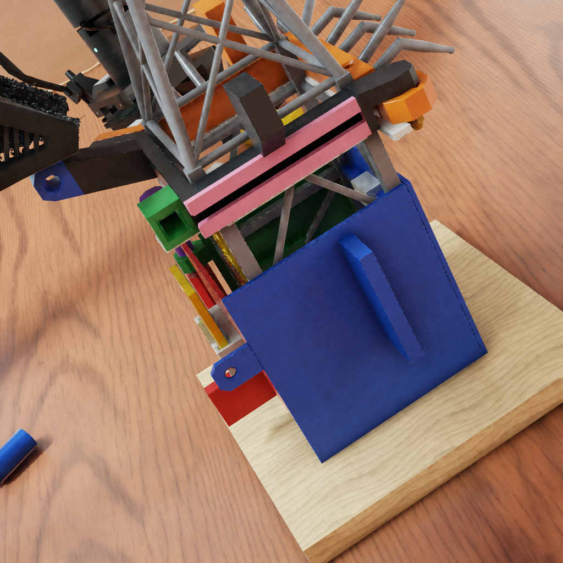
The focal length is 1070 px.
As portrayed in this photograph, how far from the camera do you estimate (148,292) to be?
84.9cm

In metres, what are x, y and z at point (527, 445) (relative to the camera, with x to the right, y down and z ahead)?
(0.126, 0.084, 0.551)

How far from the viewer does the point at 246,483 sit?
0.623m

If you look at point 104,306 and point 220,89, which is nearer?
point 220,89

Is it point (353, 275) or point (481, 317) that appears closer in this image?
point (353, 275)

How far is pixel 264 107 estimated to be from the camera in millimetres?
455

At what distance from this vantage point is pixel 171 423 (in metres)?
0.700

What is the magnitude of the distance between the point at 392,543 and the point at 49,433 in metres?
0.307

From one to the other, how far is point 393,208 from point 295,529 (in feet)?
0.565

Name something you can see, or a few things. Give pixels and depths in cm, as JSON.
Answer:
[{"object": "yellow rectangular block", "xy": [186, 285], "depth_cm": 56.5}, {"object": "rod", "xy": [15, 445], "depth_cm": 73.3}]

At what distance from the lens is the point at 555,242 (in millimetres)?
670

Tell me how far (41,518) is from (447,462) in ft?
0.914

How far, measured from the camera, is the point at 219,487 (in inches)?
24.83

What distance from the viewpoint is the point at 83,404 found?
30.07 inches

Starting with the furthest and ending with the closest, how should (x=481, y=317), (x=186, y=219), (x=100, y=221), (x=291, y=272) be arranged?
(x=100, y=221), (x=481, y=317), (x=291, y=272), (x=186, y=219)

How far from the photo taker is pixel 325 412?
569 millimetres

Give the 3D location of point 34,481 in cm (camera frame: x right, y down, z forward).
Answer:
(-16.5, 13.4, 71.7)

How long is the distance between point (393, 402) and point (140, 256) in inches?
14.81
